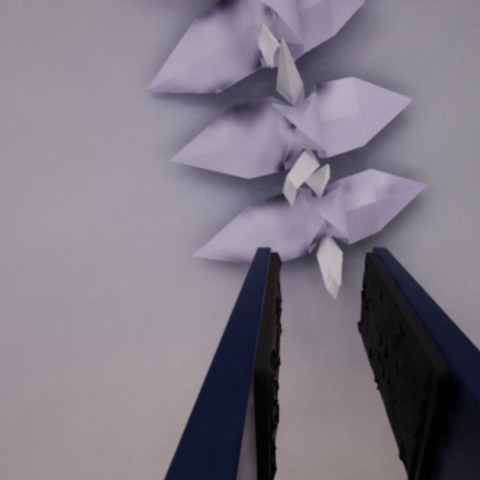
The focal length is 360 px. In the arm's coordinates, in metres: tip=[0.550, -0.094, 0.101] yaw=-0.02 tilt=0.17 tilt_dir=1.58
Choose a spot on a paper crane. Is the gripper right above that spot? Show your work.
Paper crane: pixel (333, 212)
Going straight down, the gripper lands at: (313, 265)
Gap right in the image ≈ 0.005 m
Gap up in the image ≈ 0.022 m
Image right, in the arm's axes = (cos(yaw), sin(yaw)) = (cos(-0.02), sin(-0.02)) = (1.000, -0.020)
Image up, in the arm's axes = (-sin(yaw), cos(yaw)) = (0.020, 1.000)
Move = gap right * image right + gap up * image up = 0.005 * (1.000, -0.020) + 0.022 * (0.020, 1.000) = (0.005, 0.022) m
Goal = tip + move = (0.550, -0.094) + (0.005, 0.022) = (0.555, -0.072) m
Distance to move = sqrt(0.005^2 + 0.022^2) = 0.023 m
Lined up (within 0.02 m)? 0.023 >= 0.02, so no
